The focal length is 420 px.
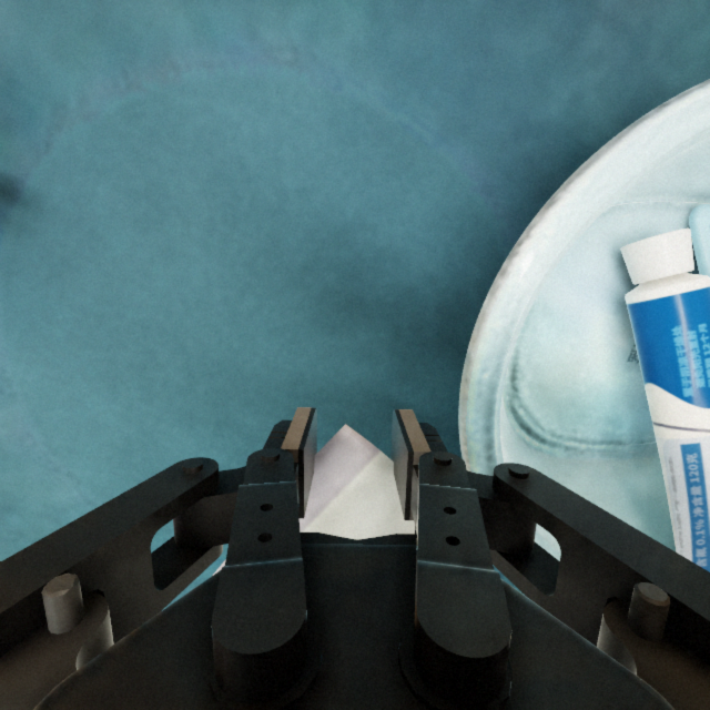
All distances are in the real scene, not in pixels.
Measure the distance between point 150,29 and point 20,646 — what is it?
0.241m

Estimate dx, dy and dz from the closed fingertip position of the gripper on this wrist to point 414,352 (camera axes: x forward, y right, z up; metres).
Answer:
(0.105, 0.036, 0.032)

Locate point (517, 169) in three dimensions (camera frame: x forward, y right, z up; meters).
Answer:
(0.225, 0.087, 0.099)

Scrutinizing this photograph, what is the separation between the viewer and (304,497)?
0.404ft

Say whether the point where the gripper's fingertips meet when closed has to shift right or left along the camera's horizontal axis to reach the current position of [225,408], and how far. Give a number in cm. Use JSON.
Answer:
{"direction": "left", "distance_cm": 8.0}

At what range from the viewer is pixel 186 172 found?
0.217 meters

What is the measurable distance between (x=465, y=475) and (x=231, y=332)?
0.585 feet

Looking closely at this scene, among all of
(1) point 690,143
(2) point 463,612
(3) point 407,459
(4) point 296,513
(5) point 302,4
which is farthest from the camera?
(5) point 302,4

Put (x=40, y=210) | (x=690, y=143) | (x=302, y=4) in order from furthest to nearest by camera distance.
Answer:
(x=40, y=210) → (x=302, y=4) → (x=690, y=143)

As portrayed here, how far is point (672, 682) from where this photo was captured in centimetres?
6.2

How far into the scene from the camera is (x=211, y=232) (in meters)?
0.227

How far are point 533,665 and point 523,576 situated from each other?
4.5 cm

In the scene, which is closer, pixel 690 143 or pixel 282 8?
pixel 690 143

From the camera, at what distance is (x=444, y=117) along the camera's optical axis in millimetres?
215

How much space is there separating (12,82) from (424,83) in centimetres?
19.8

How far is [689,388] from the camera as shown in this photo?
0.208m

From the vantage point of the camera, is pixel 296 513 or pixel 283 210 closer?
pixel 296 513

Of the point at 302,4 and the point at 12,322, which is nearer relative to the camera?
the point at 302,4

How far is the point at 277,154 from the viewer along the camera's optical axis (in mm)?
216

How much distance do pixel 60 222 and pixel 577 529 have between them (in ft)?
0.866

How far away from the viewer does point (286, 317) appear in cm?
24.5

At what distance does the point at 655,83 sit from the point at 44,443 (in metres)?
0.400

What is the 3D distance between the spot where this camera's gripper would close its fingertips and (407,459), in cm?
3.5

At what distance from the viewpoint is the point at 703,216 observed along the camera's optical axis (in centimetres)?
22.6

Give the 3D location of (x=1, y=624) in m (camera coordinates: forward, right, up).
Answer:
(0.063, -0.053, -0.040)

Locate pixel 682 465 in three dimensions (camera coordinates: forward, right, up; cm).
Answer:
(21.4, 16.7, -5.6)

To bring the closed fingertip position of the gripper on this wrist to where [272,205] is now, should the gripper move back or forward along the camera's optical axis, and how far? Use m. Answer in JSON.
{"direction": "forward", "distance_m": 0.074}
